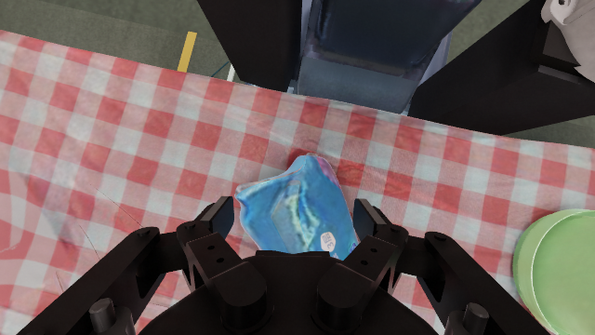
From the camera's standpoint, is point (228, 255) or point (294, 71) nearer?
point (228, 255)

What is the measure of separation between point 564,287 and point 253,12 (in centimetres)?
50.6

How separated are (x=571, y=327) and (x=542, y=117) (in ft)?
1.044

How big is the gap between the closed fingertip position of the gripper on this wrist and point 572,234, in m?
0.299

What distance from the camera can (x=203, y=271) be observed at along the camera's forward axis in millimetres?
68

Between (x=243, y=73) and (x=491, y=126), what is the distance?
0.584 m

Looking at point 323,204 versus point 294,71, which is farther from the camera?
point 294,71

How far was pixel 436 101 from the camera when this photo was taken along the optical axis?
485mm

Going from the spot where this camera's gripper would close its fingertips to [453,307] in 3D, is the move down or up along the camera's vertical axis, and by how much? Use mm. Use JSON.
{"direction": "down", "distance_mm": 23}

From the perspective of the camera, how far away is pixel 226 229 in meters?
0.133

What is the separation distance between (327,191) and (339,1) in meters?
0.275

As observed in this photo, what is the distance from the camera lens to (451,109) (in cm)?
42.2

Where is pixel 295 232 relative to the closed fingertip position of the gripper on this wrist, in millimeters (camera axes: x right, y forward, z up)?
(0, 53, -36)

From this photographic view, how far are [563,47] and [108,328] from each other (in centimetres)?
47.2

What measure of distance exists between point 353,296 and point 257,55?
49.1 centimetres

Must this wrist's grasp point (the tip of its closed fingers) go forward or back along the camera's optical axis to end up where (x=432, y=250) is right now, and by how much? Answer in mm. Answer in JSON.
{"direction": "back", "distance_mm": 63}

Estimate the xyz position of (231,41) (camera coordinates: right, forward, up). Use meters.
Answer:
(-0.134, 0.427, 0.258)

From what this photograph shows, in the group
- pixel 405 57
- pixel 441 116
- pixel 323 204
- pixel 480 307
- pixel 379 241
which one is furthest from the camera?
pixel 441 116

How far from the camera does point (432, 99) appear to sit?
505 mm

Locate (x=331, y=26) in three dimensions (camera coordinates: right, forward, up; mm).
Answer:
(57, 349, 235)

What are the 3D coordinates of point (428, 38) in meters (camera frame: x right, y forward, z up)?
(0.205, 0.327, 0.202)

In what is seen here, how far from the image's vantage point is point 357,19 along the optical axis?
0.321 m

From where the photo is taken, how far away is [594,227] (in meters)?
0.212

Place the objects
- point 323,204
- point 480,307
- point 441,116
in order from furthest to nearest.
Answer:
point 441,116
point 323,204
point 480,307

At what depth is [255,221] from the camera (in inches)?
8.44

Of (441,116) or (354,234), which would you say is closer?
(354,234)

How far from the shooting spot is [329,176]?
23.2cm
